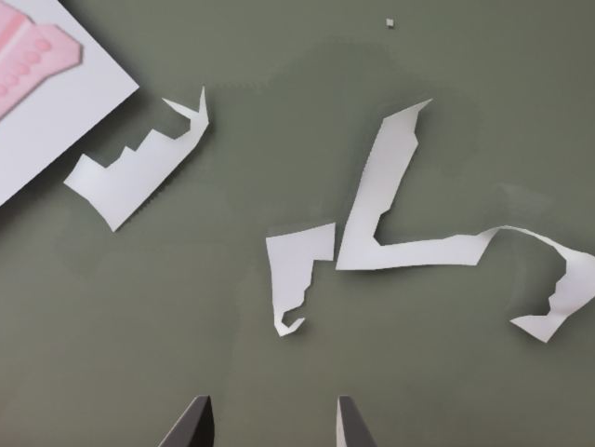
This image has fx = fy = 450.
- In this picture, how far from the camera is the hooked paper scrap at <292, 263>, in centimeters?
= 15.1
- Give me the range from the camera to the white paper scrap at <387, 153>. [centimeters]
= 12.8
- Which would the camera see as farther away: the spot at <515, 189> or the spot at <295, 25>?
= spot at <515, 189>
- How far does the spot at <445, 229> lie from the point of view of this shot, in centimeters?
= 14.5
